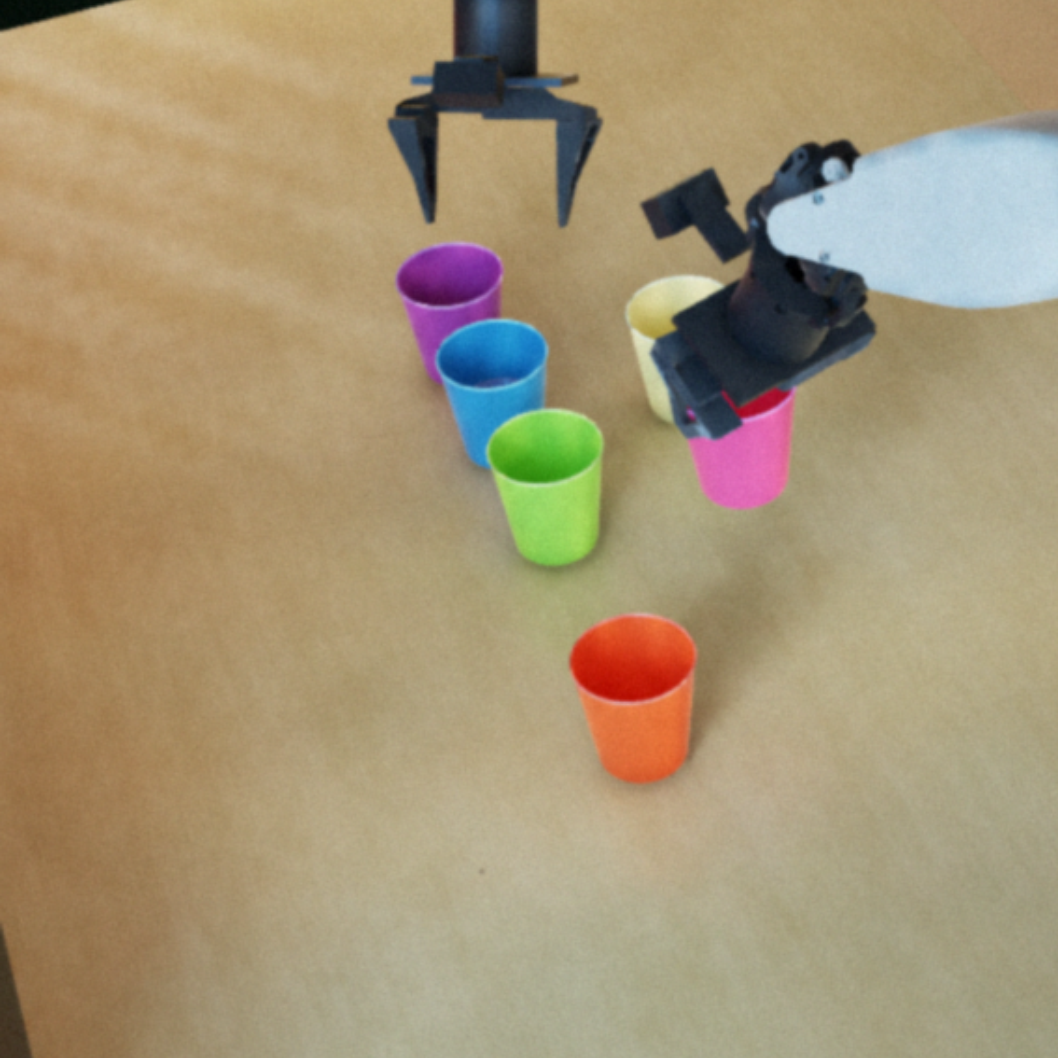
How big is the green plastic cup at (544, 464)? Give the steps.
Physical span ~ 10.2 cm
Edges: (544, 408), (544, 564)
Span in the image = 564 - 408 = 156 px
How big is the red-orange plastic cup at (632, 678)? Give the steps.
Physical span ~ 10.0 cm
Edges: (632, 613), (632, 781)
Span in the image = 781 - 613 = 168 px
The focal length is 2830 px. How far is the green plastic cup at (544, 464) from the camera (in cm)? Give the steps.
Distance = focal length * physical span / span in the image = 2830 * 10.2 / 156 = 185.0 cm
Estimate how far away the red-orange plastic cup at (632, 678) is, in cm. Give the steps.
Distance = focal length * physical span / span in the image = 2830 * 10.0 / 168 = 168.5 cm
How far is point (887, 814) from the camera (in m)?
1.668
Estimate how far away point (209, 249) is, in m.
2.164
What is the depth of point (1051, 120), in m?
1.404
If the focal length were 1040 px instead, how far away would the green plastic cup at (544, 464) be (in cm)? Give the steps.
Distance = focal length * physical span / span in the image = 1040 * 10.2 / 156 = 68.0 cm
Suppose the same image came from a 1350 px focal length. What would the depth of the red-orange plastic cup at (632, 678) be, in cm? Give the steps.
Distance = focal length * physical span / span in the image = 1350 * 10.0 / 168 = 80.4 cm
